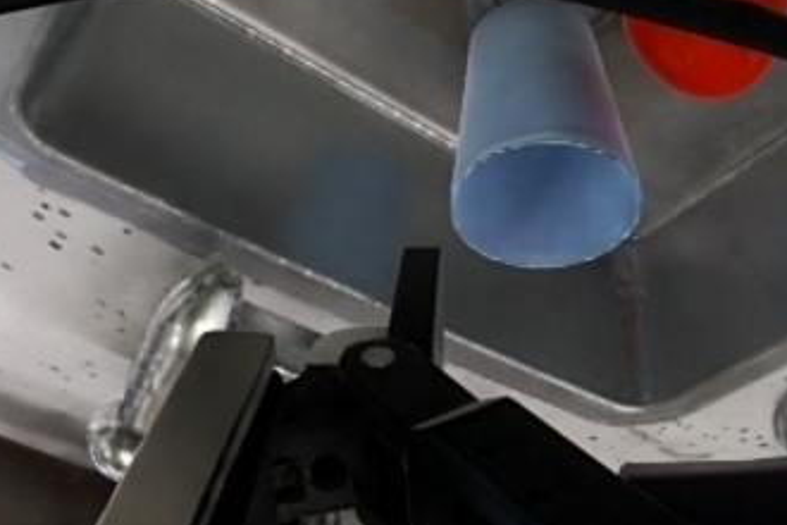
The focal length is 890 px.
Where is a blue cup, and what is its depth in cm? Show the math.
Pixel: (513, 173)
Edge pixels: (488, 14), (565, 265)
Size in the image = √((565 − 488)² + (265 − 14)²) = 263 px
Physical size ≈ 7.4 cm
Depth = focal length × physical size / size in the image = 890 × 7.4 / 263 = 25.0 cm
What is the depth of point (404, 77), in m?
0.271
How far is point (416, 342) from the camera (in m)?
0.125
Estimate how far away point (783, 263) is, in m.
0.280
